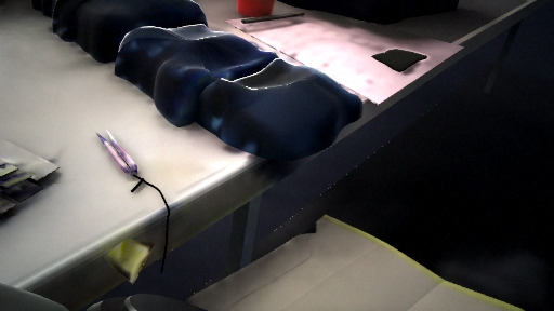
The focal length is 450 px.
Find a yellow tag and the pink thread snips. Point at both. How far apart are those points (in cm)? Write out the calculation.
Yellow tag: at (128, 253), depth ≈ 46.0 cm
Pink thread snips: at (113, 154), depth ≈ 56.6 cm
Offset in the image plane ≈ 11.4 cm
Depth offset = 56.6 − 46.0 = 10.6 cm
Total distance = √(offset in the image plane² + depth offset²) = √(11.4² + 10.6²) = 15.6 cm
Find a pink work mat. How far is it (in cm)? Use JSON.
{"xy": [321, 37], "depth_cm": 109.3}
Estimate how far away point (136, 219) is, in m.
0.49
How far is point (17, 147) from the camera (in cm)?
54.6
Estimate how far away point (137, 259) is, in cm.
46.0
